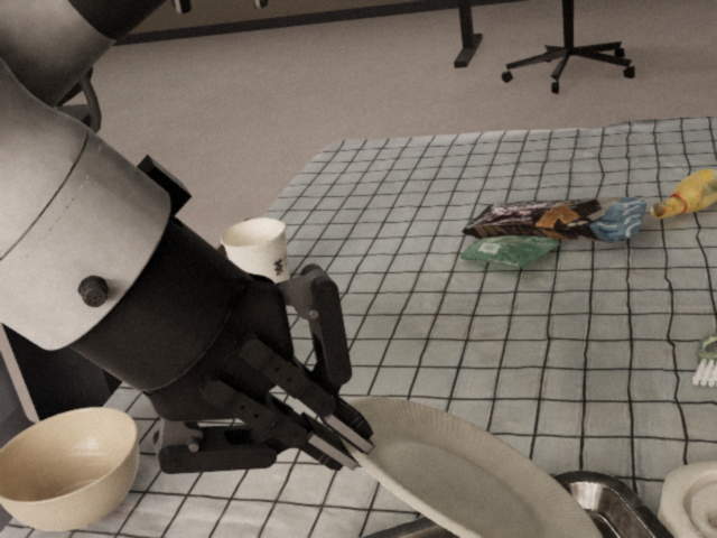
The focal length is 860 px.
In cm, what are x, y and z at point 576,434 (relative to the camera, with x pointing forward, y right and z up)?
(68.5, 17.3, -13.1)

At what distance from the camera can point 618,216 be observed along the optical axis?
951 millimetres

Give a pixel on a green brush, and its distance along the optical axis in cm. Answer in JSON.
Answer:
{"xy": [704, 373], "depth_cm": 71.3}

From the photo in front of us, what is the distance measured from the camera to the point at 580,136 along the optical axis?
129.4cm

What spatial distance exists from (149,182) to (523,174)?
0.883m

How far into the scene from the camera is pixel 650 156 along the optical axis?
1179 millimetres

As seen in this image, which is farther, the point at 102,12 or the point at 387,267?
the point at 387,267

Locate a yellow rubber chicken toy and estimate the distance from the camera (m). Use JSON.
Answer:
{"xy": [682, 200], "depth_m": 0.992}

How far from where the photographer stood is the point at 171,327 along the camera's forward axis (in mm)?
370

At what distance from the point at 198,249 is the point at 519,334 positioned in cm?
50.1

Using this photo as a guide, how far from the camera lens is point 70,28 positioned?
14.93 inches

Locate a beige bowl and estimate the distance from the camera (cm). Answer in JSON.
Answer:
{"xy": [82, 462], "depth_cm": 72.8}

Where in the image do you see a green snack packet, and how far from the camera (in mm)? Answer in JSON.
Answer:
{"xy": [509, 248], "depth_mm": 945}

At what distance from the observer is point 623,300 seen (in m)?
0.853

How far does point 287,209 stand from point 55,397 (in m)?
0.418

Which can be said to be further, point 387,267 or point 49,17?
point 387,267

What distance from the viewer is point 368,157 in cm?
136.2

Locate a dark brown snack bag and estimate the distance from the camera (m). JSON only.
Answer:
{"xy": [627, 212], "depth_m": 0.958}

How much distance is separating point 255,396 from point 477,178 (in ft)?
2.723

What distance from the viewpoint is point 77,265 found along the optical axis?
0.339 metres

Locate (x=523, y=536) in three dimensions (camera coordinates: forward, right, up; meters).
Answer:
(0.488, 0.093, -0.151)

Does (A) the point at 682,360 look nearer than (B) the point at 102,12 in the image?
No
